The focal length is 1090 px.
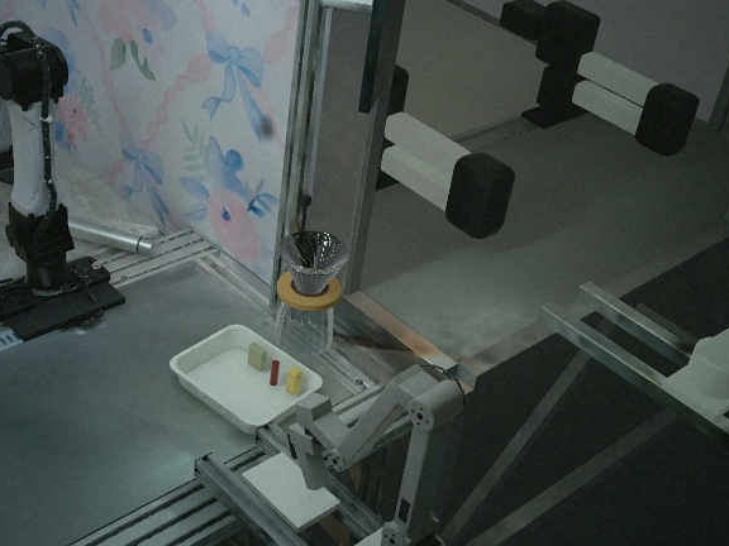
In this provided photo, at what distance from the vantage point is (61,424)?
5.078ft

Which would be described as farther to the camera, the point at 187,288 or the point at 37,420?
the point at 187,288

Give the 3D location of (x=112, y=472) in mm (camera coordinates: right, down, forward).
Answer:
(-343, 271, 1487)

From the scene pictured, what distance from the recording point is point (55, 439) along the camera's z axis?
1.522 metres

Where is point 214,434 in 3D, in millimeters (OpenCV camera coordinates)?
(-215, 232, 1571)

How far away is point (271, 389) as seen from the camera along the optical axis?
5.456ft

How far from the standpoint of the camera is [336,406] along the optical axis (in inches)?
65.18

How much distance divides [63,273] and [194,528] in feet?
1.727

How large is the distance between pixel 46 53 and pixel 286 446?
2.155ft

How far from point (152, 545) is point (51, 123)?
2.094 feet

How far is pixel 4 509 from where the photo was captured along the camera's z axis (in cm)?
141.0

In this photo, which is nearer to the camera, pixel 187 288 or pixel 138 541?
pixel 138 541

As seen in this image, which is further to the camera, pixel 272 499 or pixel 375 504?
pixel 375 504

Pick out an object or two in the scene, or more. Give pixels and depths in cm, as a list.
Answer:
- silver cylinder [98,233]: 189.6 cm
- coffee dripper [311,260]: 170.5 cm
- dripper stand ring [314,302]: 167.4 cm

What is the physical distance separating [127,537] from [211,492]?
131 mm

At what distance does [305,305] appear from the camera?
1.667 meters

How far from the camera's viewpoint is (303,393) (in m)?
1.665

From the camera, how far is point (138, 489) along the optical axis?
146.7 cm
